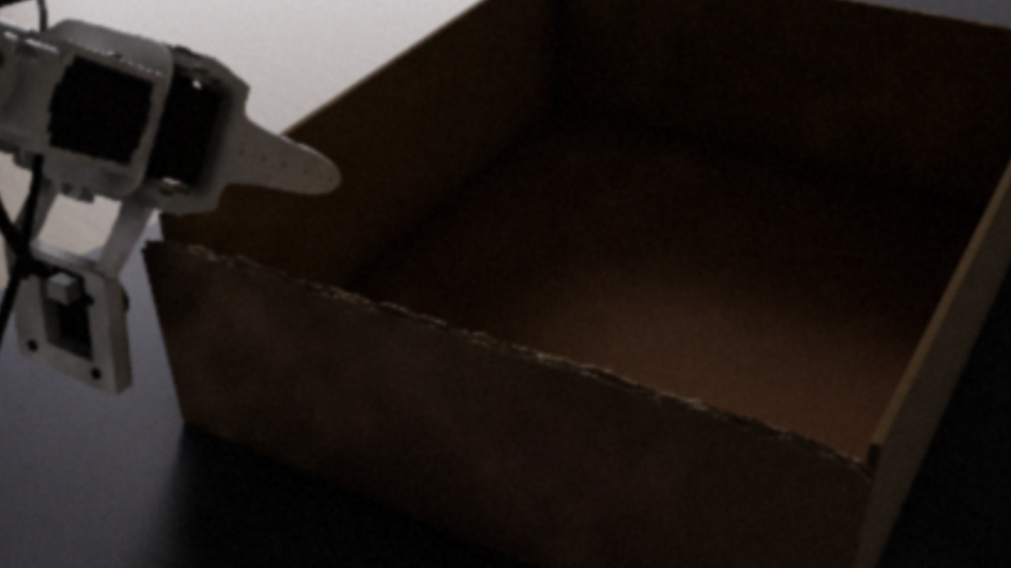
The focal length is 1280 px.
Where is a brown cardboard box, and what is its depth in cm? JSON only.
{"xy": [581, 244], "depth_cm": 56.4}
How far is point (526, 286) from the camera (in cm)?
53.8
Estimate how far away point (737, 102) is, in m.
0.62
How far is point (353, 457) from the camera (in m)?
0.43
